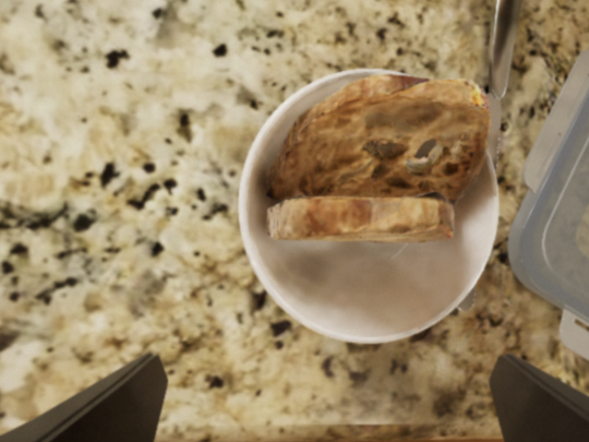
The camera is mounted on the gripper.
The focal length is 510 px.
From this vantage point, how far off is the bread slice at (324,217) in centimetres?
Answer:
15.6cm or so.
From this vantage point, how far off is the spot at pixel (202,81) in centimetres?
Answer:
23.8cm or so.
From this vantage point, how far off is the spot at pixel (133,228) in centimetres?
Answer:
23.6cm or so.
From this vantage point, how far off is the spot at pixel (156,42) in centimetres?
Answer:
23.3cm or so.
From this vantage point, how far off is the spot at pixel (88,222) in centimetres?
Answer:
23.2cm or so.
